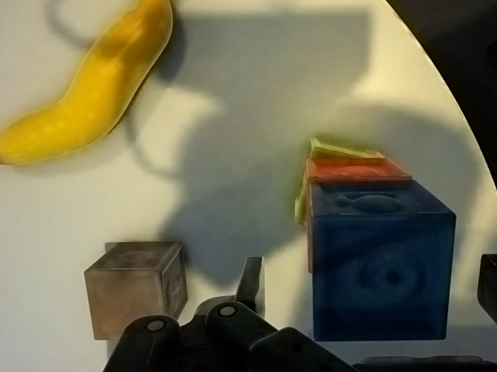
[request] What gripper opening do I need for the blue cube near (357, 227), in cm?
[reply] 5.4
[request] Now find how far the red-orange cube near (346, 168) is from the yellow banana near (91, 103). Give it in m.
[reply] 0.173
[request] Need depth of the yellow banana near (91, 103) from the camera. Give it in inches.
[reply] 10.2
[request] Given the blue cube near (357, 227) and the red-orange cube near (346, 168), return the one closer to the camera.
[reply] blue cube
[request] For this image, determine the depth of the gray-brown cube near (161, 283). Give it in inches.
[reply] 10.7
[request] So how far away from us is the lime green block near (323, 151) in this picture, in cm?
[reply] 24.9
